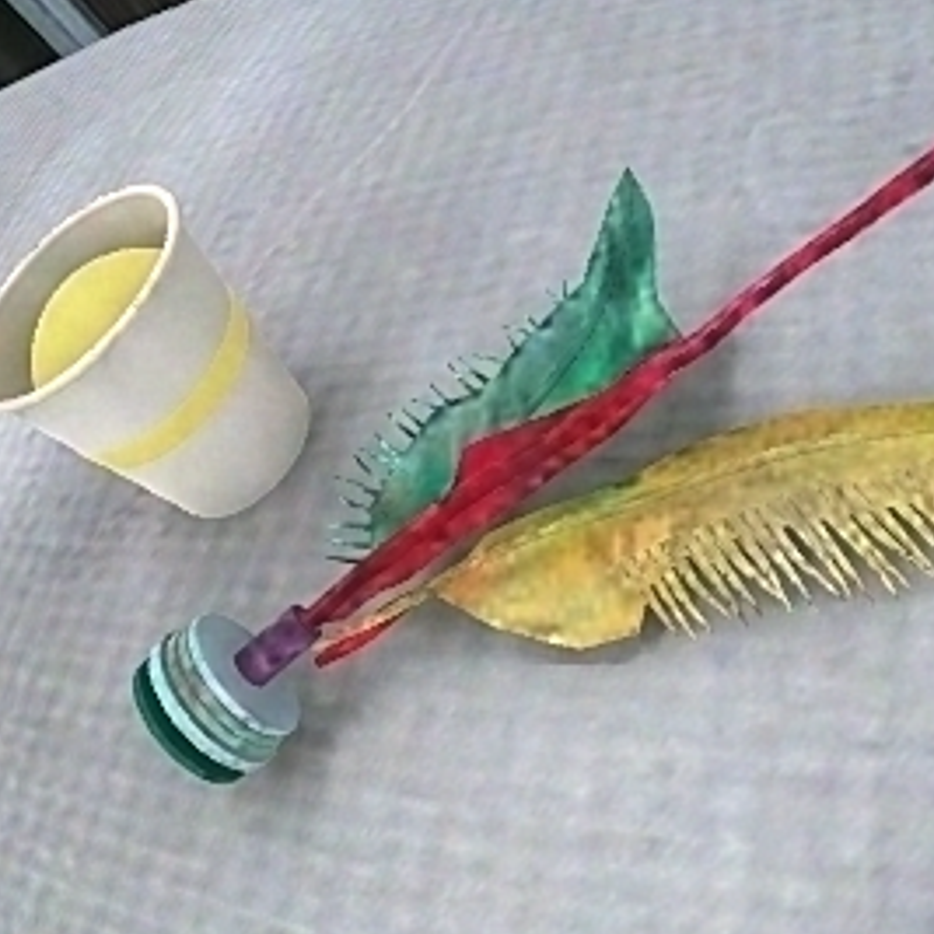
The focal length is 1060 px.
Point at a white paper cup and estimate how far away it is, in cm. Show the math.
Pixel: (187, 295)
Edges: (17, 416), (192, 241)
Size in the image = √((192 − 17)² + (416 − 241)²) = 247 px
Physical size ≈ 6.0 cm
Distance = focal length × physical size / size in the image = 1060 × 6.0 / 247 = 25.7 cm
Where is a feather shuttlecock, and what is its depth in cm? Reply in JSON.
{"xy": [592, 578], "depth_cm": 21.9}
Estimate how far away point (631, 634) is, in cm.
21.2
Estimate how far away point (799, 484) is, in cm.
20.5
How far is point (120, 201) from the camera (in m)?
0.263
